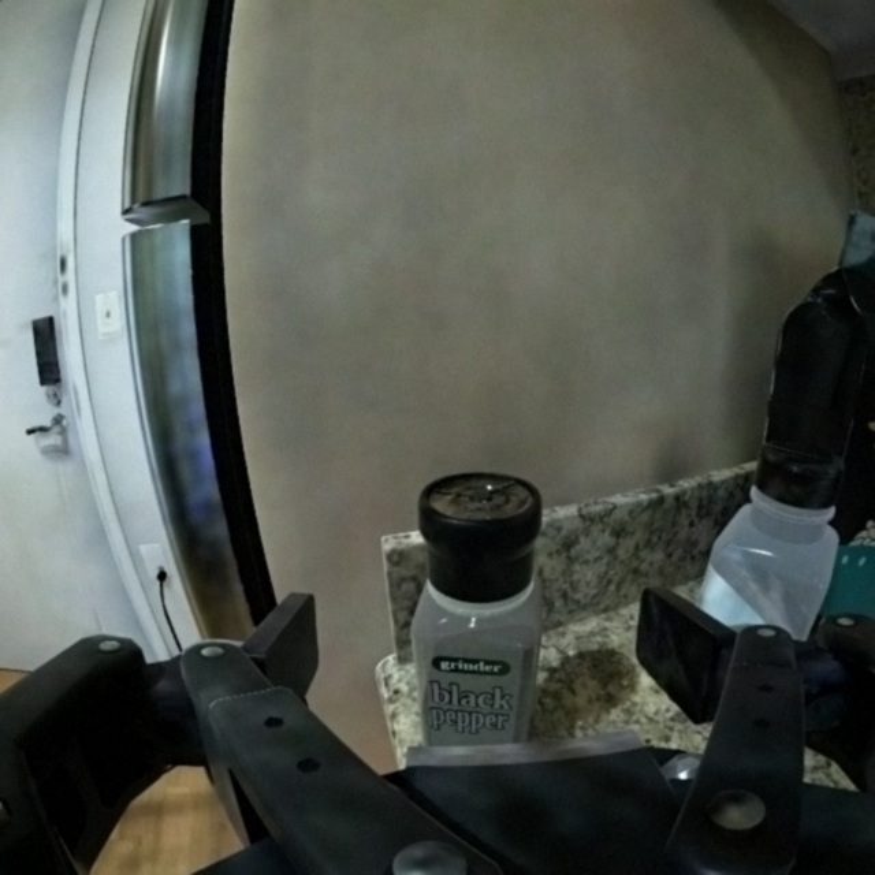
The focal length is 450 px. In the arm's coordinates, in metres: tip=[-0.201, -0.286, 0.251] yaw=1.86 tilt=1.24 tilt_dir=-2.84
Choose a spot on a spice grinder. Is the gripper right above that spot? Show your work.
Spice grinder: at (490, 648)
Where the gripper would land: (471, 838)
Offset right in the image ≈ 0.009 m
Offset up in the image ≈ 0.038 m
Image right, in the arm's axes = (cos(yaw), sin(yaw)) = (cos(1.86), sin(1.86)) = (-0.285, 0.958)
Image up, in the arm's axes = (-sin(yaw), cos(yaw)) = (-0.958, -0.285)
Move = offset right * image right + offset up * image up = 0.009 * (-0.285, 0.958) + 0.038 * (-0.958, -0.285) = (-0.039, -0.002) m
New position = tip + move = (-0.201, -0.286) + (-0.039, -0.002) = (-0.240, -0.288) m
Distance to move = sqrt((-0.039)^2 + (-0.002)^2) = 0.039 m
Lined up (within 0.02 m)? 0.039 >= 0.02, so no
